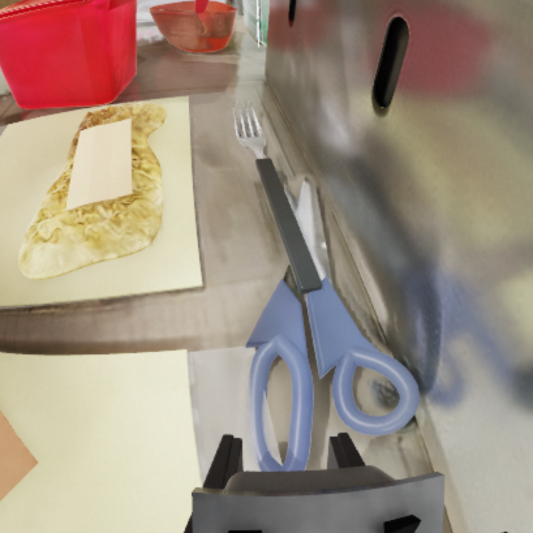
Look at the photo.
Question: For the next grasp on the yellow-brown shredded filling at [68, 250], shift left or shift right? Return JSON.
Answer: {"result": "left"}

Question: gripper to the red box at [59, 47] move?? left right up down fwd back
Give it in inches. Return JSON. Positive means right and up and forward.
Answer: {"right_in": -8.2, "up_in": 10.5, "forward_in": 4.9}

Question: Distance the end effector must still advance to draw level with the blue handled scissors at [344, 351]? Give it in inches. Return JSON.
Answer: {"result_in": 1.7}

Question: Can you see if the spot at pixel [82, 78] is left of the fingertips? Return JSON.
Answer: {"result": true}

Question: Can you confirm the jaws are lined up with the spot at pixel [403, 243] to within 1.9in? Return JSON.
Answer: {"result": false}

